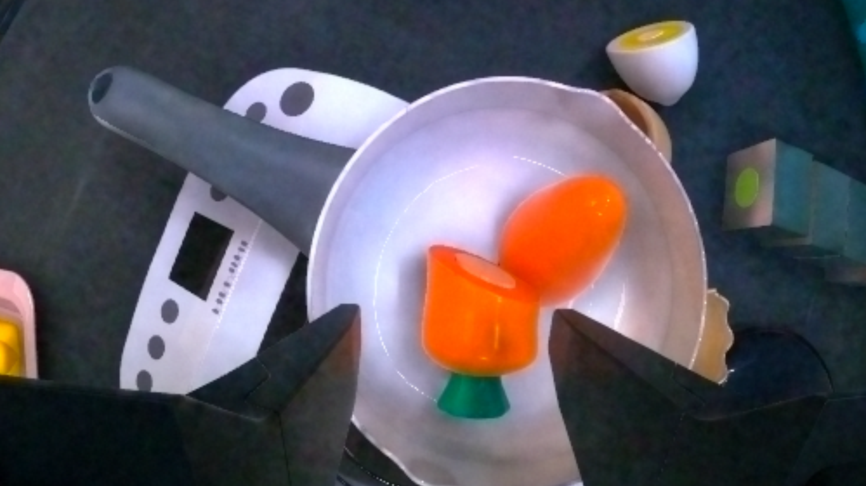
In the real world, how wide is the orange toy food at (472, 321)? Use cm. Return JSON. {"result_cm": 3.2}
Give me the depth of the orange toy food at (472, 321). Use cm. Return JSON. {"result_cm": 13.3}
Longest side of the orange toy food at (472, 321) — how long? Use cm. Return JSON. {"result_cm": 4.6}
